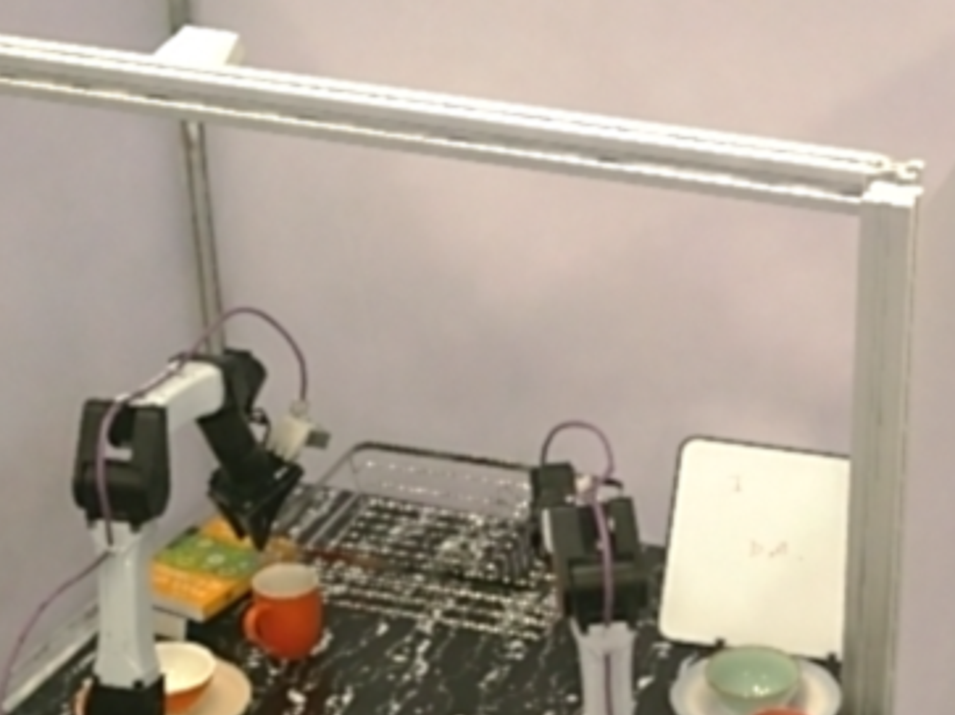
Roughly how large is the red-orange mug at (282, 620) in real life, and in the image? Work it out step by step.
True span ≈ 12.3 cm
Edge pixels: (282, 565), (282, 659)
Span in pixels = 659 - 565 = 94 px
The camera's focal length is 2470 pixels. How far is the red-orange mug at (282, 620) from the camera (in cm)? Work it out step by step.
Depth = focal length × true span / span in pixels = 2470 × 12.3 / 94 = 323.2 cm
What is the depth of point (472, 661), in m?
3.19
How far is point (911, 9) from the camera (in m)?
3.00
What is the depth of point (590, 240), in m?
3.28
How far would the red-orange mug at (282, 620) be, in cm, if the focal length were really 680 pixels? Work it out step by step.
Depth = focal length × true span / span in pixels = 680 × 12.3 / 94 = 89.0 cm
